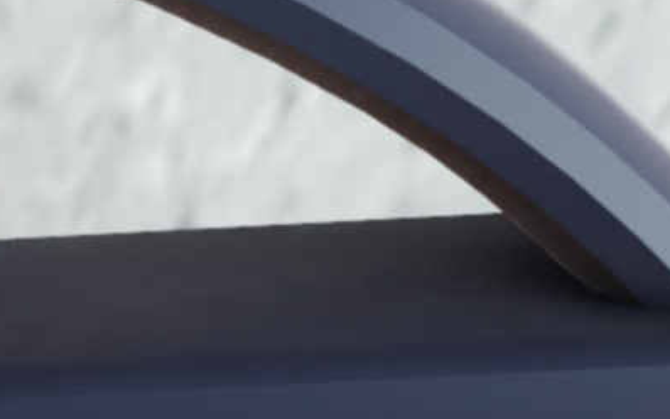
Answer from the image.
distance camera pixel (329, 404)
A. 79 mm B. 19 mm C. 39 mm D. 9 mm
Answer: A
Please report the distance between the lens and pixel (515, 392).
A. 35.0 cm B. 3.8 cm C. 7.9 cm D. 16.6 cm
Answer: C
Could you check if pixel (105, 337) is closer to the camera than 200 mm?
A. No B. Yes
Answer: B
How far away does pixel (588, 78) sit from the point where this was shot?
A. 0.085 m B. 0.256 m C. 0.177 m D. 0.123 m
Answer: A
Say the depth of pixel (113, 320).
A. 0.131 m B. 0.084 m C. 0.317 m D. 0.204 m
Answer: B
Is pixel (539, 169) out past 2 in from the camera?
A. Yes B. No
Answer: A
